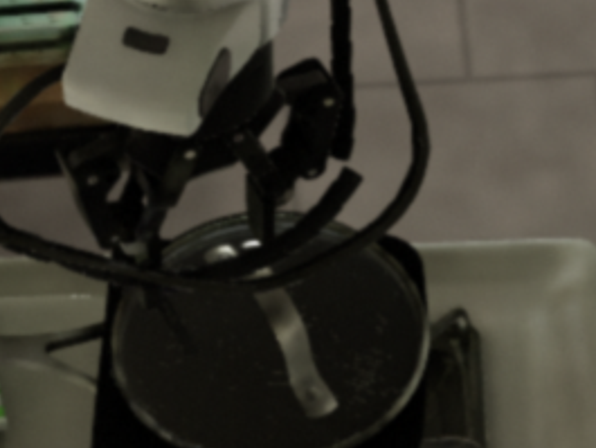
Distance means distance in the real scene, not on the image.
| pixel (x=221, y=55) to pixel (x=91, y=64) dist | 0.2 ft |
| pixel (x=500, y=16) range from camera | 10.7 ft |
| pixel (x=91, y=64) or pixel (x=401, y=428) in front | pixel (x=91, y=64) |
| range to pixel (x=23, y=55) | 7.3 ft |
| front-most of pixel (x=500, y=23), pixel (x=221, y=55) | pixel (x=221, y=55) |
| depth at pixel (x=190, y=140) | 5.1 ft |
